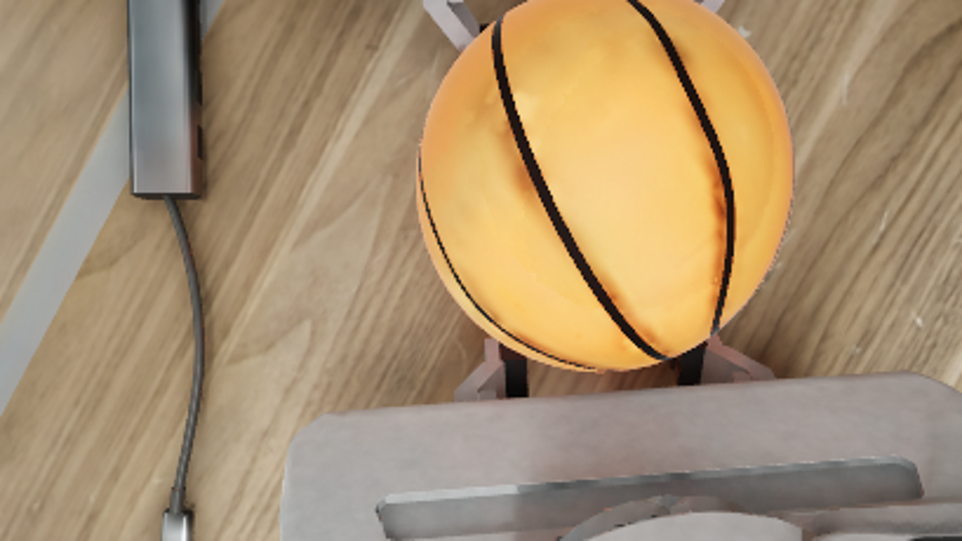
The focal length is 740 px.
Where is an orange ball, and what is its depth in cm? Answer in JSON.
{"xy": [622, 252], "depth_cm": 19.0}
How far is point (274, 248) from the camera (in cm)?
31.5
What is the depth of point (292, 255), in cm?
31.5
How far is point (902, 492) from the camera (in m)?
0.193
